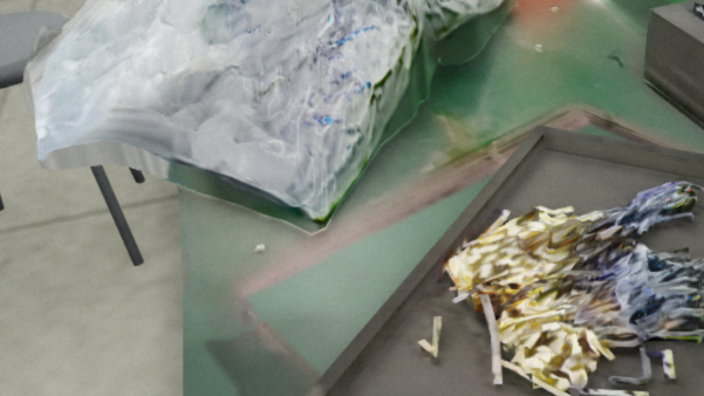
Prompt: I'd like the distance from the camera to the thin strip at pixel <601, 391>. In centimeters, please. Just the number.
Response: 34.2

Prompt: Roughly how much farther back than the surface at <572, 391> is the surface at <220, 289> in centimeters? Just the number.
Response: 10.8

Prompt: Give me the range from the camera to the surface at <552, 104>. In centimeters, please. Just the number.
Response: 57.1

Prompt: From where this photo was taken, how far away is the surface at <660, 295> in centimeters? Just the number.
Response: 37.3

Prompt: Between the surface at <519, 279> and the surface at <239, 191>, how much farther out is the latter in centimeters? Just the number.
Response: 11.2

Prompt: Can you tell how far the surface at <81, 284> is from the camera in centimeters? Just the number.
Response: 170.5

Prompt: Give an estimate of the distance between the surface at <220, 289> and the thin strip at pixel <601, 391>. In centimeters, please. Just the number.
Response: 20.0

